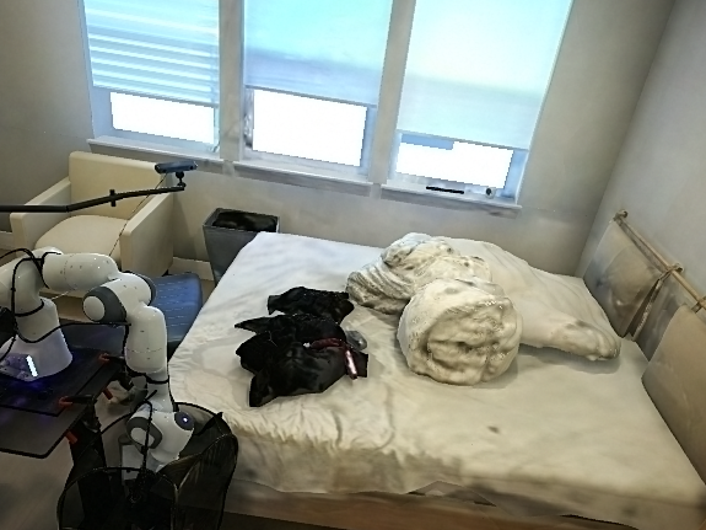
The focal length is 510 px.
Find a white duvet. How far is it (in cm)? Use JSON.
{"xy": [458, 309], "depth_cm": 202.7}
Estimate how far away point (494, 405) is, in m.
1.989
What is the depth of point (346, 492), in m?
1.748
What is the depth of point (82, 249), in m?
2.929
